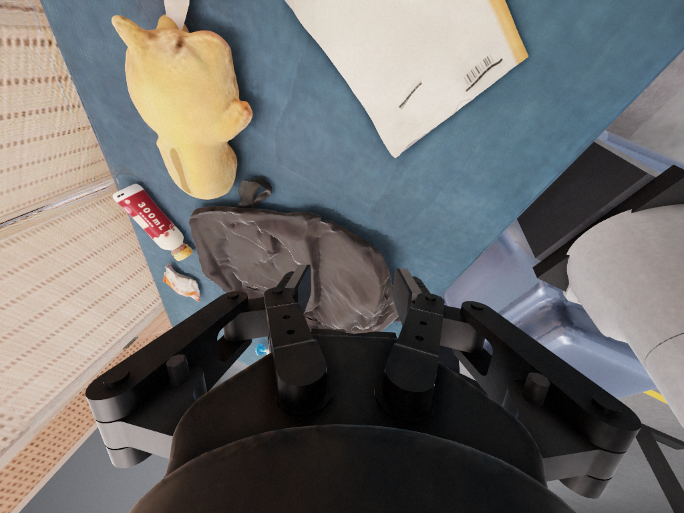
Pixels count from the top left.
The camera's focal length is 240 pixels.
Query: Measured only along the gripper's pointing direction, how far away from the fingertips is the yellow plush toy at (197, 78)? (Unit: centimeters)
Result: Projected onto the approach axis, the distance from the fingertips to the yellow plush toy at (197, 78) comes to 16.0 cm.
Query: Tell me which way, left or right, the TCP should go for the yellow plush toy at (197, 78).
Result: The side of the gripper that the yellow plush toy at (197, 78) is on is the left.
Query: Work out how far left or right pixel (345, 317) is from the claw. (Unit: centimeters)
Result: To line the gripper up with pixel (345, 317), it needs to move 1.0 cm left.
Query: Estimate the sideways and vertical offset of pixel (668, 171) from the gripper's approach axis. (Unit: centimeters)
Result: The alignment correction needed for pixel (668, 171) in the gripper's frame is 32.7 cm right and 6.9 cm up.
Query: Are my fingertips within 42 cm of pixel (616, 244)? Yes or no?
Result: yes
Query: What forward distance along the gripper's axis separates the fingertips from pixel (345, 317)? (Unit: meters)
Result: Along where the gripper points, the separation between its tips and pixel (345, 317) is 0.284 m.
